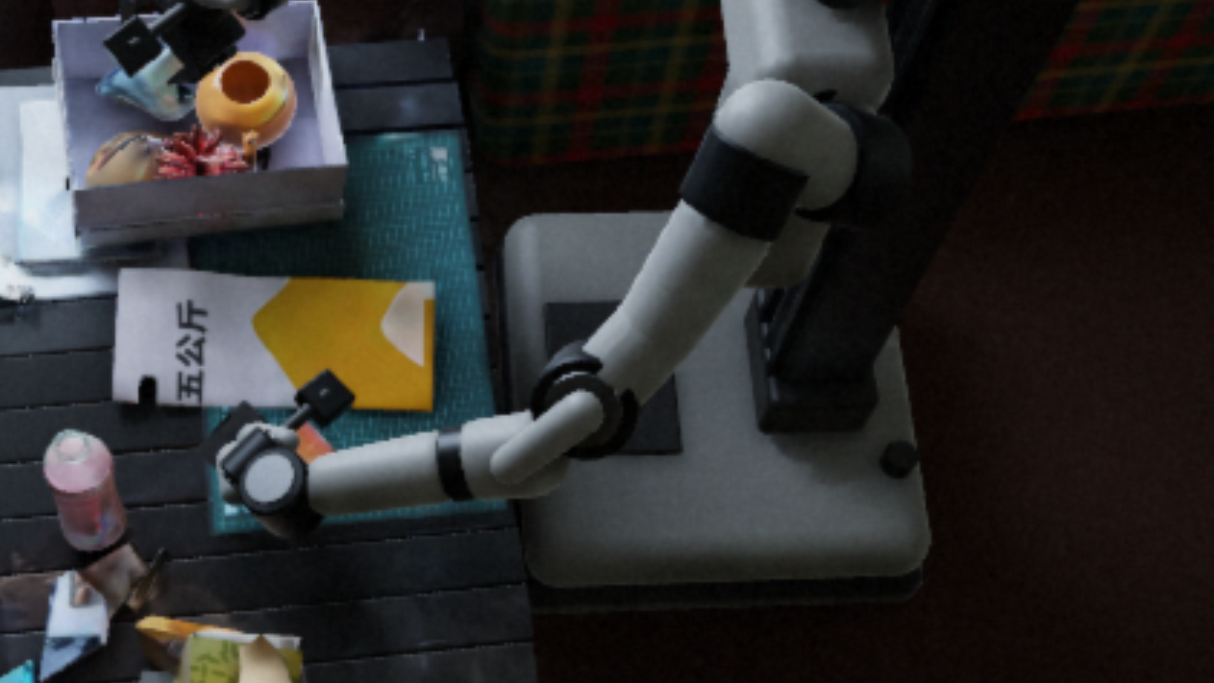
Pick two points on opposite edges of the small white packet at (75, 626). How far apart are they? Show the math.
Real size ≈ 5.7 cm
Opposite edges: (46, 623), (106, 631)
Apparent size = √((106 − 46)² + (631 − 623)²) = 61 px
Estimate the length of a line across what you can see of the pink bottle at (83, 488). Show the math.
Real size ≈ 5.5 cm
Opposite edges: (55, 496), (114, 481)
Apparent size = √((114 − 55)² + (496 − 481)²) = 61 px
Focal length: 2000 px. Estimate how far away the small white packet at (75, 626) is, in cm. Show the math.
Depth = focal length × real size / apparent size = 2000 × 5.7 / 61 = 186.9 cm
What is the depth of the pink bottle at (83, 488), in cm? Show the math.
Depth = focal length × real size / apparent size = 2000 × 5.5 / 61 = 180.3 cm
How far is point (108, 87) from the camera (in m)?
2.103
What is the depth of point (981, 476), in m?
2.552
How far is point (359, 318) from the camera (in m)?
2.061
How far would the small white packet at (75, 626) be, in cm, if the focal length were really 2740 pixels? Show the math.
Depth = focal length × real size / apparent size = 2740 × 5.7 / 61 = 256.0 cm
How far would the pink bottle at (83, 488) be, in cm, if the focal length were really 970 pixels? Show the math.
Depth = focal length × real size / apparent size = 970 × 5.5 / 61 = 87.5 cm
